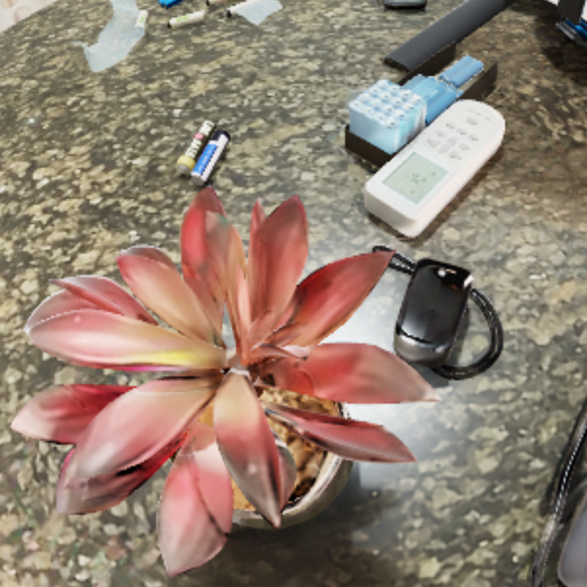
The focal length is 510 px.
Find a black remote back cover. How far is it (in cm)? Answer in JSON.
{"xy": [482, 6], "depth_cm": 49.0}
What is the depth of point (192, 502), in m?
0.118
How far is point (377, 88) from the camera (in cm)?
35.4
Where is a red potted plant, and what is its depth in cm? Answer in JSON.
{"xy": [244, 414], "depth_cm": 12.5}
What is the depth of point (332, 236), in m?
0.335
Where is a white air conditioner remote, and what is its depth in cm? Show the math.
Position in the image: (433, 188)
Opposite edges: (411, 141), (462, 189)
Size in pixels = sqrt((462 - 411)^2 + (189 - 141)^2) = 70 px
Physical size ≈ 4.8 cm
Distance from the camera = focal length * physical size / size in pixels = 510 * 4.8 / 70 = 35.0 cm
